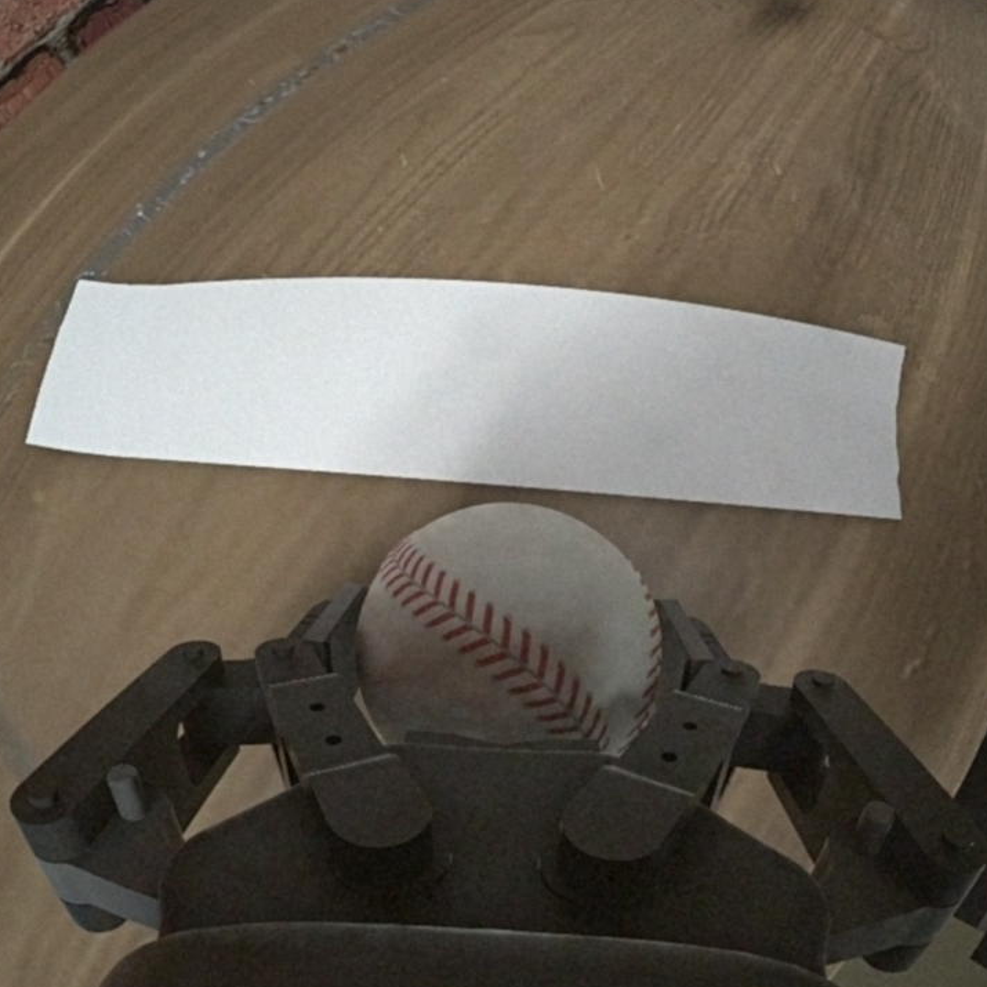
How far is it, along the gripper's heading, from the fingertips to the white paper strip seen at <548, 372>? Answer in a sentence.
The along-axis distance from the fingertips to the white paper strip seen at <548, 372> works out to 6.5cm.
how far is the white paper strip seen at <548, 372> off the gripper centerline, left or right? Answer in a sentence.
To line the gripper up with the white paper strip seen at <548, 372>, it needs to move 1.2cm to the right.
